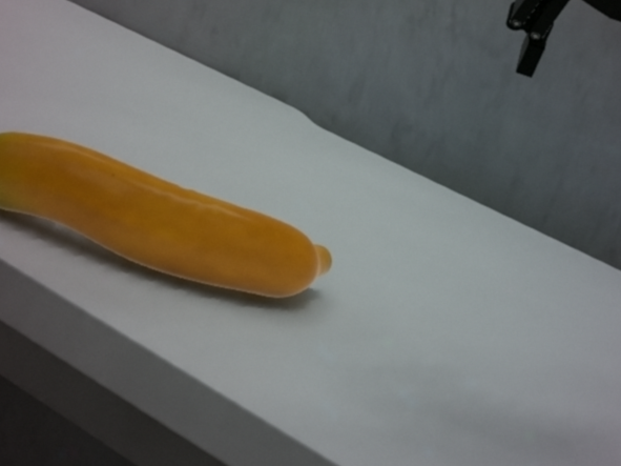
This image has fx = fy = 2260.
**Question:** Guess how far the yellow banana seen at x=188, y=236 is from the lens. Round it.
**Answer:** around 101 cm

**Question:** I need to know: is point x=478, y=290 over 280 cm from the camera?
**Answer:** no

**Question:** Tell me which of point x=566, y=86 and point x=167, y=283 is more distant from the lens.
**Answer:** point x=566, y=86

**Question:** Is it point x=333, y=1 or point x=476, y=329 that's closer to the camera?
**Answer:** point x=476, y=329

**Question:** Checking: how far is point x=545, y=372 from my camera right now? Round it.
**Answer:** around 109 cm

